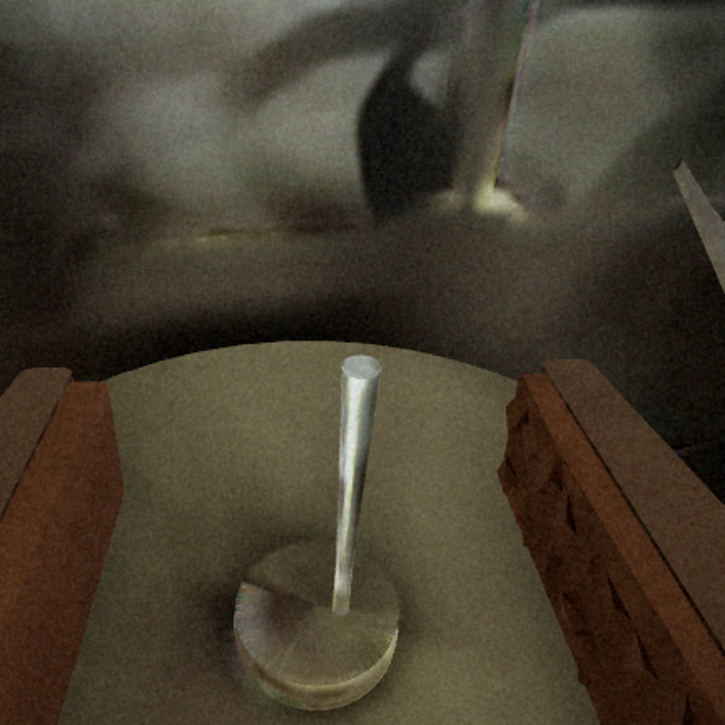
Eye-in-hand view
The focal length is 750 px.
Which is closer: pixel 486,316, pixel 194,395?
Going with pixel 194,395.
Pixel 610,301 — depth in inches?
Estimated at 5.6 in.
Which of these is closer to the viewer: pixel 405,645 or pixel 710,475?
Pixel 405,645 sits closer.
What's the as-the-crow-flies distance from pixel 194,395 to pixel 710,475 in inches?
Estimated: 4.1 in.
What distance separates pixel 405,645 from pixel 700,167 in inches?
3.9 in or so.
What's the z-distance of pixel 700,167 from the camera in inches?
Looks like 5.2 in.
What's the range from the camera to pixel 86,309 in inches?
4.8 in from the camera.
